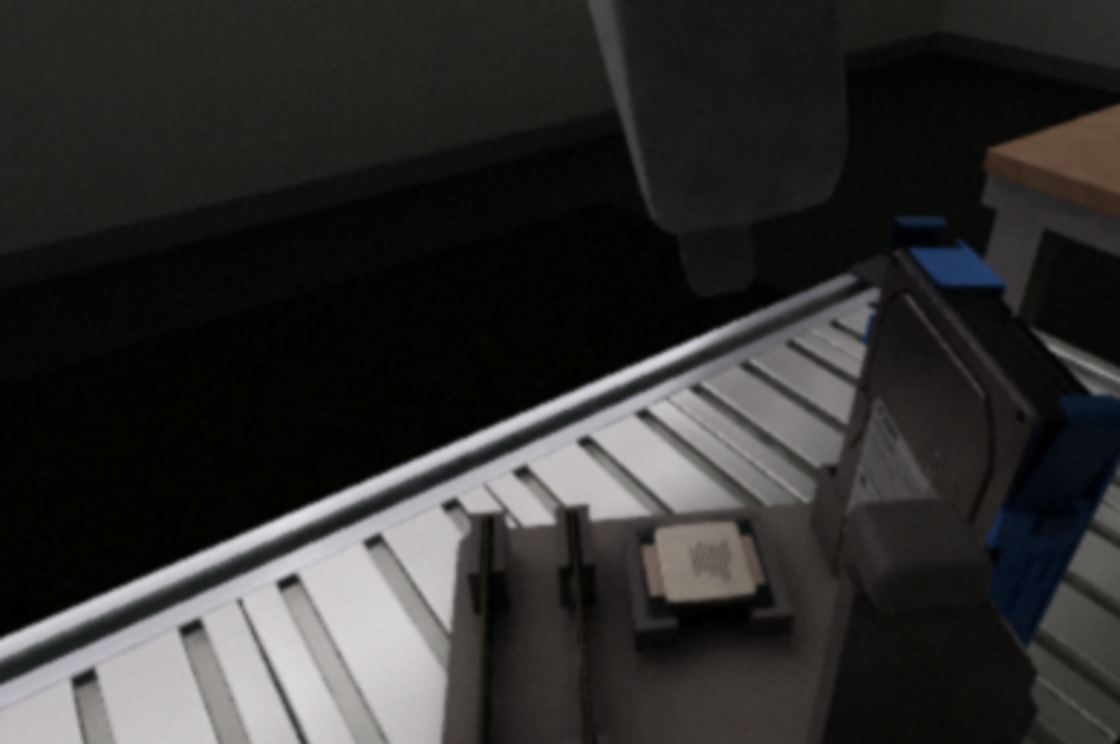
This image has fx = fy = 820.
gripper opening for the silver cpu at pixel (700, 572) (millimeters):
50
